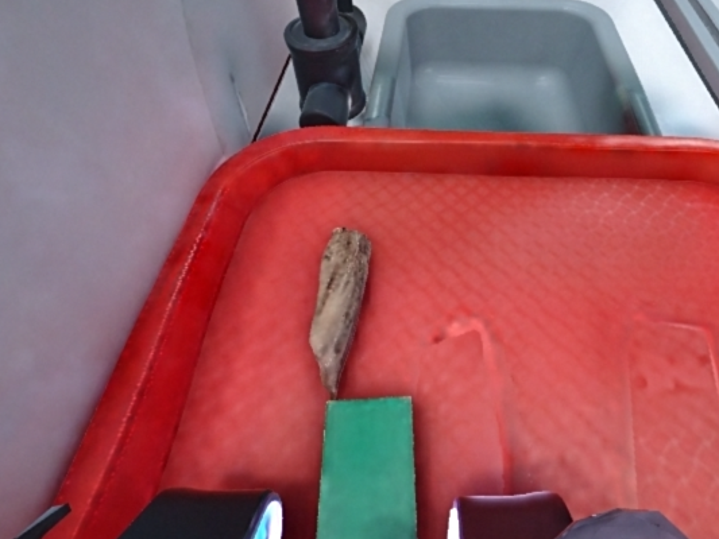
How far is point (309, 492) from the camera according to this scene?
0.433 feet

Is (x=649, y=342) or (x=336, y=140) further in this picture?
(x=336, y=140)

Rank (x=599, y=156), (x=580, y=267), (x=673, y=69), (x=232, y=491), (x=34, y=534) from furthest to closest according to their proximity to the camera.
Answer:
1. (x=673, y=69)
2. (x=599, y=156)
3. (x=580, y=267)
4. (x=232, y=491)
5. (x=34, y=534)

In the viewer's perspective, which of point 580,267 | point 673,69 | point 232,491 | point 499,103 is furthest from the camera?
point 499,103

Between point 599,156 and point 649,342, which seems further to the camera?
point 599,156

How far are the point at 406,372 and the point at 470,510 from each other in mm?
59

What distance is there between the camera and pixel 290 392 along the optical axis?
0.494 feet

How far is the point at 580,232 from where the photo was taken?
0.170 metres

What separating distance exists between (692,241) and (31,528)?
0.784 feet

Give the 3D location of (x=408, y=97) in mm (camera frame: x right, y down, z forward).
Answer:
(43, -146, 319)

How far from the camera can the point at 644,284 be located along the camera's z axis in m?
0.152

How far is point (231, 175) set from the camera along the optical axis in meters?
0.196

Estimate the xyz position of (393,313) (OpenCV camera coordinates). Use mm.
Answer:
(15, 18, 162)

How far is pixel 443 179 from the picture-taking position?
199 mm

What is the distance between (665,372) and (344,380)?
12.4cm

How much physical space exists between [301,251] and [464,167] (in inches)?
3.74

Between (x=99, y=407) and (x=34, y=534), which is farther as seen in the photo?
(x=99, y=407)

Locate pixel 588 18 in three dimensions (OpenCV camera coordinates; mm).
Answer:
(185, -203, 280)

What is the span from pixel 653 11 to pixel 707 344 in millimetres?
303

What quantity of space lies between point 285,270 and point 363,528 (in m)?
0.107

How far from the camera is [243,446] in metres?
0.143

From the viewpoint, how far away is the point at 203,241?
17.8 centimetres

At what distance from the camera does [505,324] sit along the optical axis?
0.152 metres
